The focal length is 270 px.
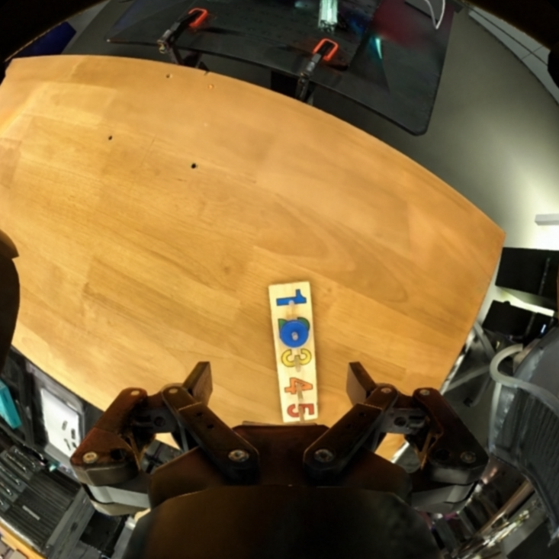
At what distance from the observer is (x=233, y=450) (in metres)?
0.07

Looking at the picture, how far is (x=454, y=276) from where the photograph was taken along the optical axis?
37.2 centimetres

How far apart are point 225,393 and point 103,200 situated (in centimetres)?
34.7

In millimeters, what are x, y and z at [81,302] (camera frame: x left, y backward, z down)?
(317, -351, 35)

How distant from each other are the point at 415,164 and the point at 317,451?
40.7cm

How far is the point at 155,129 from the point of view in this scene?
0.33 meters

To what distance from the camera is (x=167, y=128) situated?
0.33m

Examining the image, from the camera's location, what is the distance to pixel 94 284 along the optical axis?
1.145ft

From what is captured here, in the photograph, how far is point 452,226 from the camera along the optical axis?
1.187 feet

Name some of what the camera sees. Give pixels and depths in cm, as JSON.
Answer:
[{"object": "blue disc", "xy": [287, 331], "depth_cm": 34.7}]

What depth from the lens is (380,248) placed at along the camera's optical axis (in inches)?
14.22

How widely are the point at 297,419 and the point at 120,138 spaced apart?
0.51 m

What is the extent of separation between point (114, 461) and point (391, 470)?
0.289 feet

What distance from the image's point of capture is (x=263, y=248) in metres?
0.35

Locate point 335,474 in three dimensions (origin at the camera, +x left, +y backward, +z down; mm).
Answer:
(-17, -64, 57)
